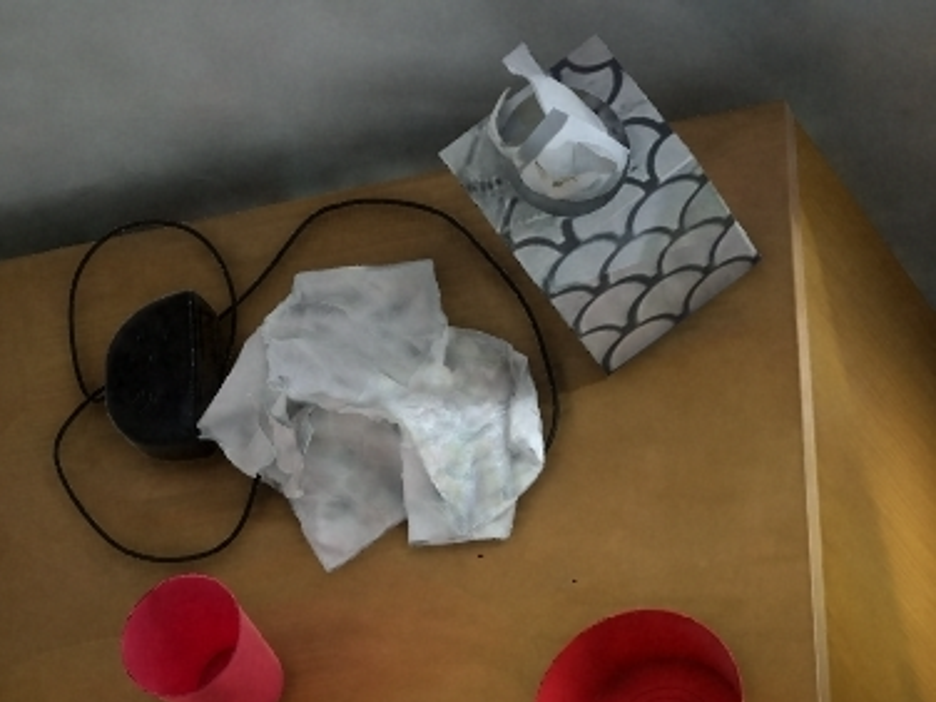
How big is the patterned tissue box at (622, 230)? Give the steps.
True size ≈ 16.7 cm
Edge pixels: (517, 92), (686, 315)
Size in pixels = √((686 - 517)² + (315 - 92)²) = 280 px
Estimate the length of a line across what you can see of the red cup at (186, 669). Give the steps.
True size ≈ 7.4 cm
Edge pixels: (151, 694), (251, 623)
Size in pixels = √((251 - 151)² + (694 - 623)²) = 123 px
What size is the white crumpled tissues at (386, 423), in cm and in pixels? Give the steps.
True size ≈ 19.7 cm
Edge pixels: (275, 308), (500, 540)
Size in pixels = √((500 - 275)² + (540 - 308)²) = 323 px
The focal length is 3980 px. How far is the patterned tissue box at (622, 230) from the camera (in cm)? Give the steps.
Distance from the camera = focal length · true size / size in pixels = 3980 · 16.7 / 280 = 237.4 cm
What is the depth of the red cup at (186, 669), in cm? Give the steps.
Distance from the camera = focal length · true size / size in pixels = 3980 · 7.4 / 123 = 239.4 cm
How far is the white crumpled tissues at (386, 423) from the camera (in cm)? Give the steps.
Distance from the camera = focal length · true size / size in pixels = 3980 · 19.7 / 323 = 242.7 cm
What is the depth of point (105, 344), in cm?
248.0
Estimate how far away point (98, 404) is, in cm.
246.3
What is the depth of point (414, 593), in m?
2.316
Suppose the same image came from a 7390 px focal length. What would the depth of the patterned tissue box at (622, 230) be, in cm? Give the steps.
Distance from the camera = focal length · true size / size in pixels = 7390 · 16.7 / 280 = 440.8 cm
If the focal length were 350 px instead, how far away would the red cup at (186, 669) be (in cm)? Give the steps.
Distance from the camera = focal length · true size / size in pixels = 350 · 7.4 / 123 = 21.1 cm
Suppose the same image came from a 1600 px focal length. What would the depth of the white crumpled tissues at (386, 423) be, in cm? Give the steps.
Distance from the camera = focal length · true size / size in pixels = 1600 · 19.7 / 323 = 97.6 cm
